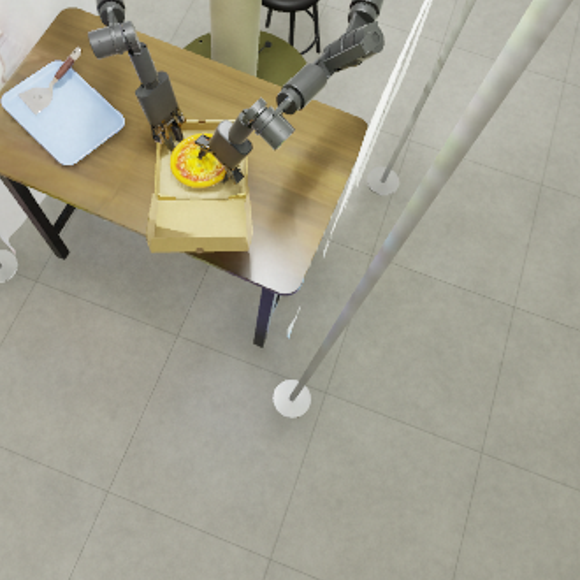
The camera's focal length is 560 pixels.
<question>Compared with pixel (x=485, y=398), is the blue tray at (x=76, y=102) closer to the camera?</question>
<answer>Yep.</answer>
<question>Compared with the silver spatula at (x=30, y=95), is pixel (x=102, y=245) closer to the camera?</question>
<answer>Nope.</answer>
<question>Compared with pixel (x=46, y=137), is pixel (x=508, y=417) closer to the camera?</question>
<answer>Nope.</answer>
